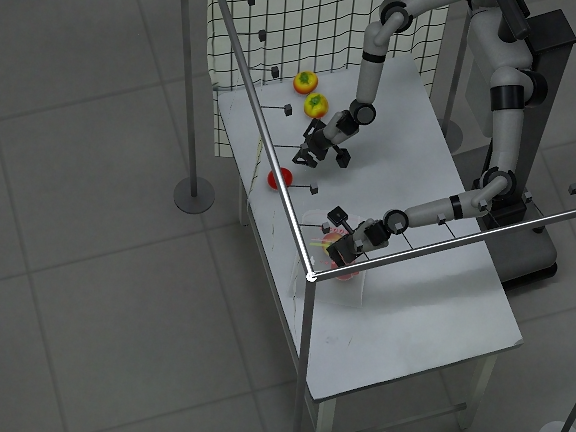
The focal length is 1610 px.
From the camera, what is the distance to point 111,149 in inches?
217.25

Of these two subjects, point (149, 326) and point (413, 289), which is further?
point (149, 326)

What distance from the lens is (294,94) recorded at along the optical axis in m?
4.773

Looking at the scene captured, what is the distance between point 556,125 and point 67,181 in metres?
1.708

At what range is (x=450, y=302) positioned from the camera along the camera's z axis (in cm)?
447.2

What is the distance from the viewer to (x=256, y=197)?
15.119 ft

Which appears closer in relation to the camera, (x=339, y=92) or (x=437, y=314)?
(x=437, y=314)

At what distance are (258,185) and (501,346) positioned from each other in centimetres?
83.6

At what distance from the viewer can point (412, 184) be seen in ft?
15.232

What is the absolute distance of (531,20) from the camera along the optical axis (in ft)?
14.226

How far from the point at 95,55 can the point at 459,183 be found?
1.644m

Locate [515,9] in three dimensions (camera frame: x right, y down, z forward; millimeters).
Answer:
(587, -533, 4130)

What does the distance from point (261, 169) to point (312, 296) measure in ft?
4.017

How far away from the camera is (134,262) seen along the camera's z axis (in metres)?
5.322

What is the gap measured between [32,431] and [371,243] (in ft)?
4.816

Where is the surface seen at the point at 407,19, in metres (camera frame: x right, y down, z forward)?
(0.318, -0.523, 4.266)

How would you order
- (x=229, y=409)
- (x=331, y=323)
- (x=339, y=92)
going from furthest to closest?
(x=229, y=409) → (x=339, y=92) → (x=331, y=323)

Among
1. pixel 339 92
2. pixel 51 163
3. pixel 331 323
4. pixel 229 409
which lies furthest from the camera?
pixel 51 163

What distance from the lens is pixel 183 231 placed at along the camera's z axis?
17.652ft

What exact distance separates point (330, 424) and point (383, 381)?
1.211 feet

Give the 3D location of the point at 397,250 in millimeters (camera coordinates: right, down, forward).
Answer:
(310, 98, 4542)

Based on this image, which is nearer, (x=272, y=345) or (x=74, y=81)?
(x=272, y=345)

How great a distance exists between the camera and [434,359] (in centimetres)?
439.1
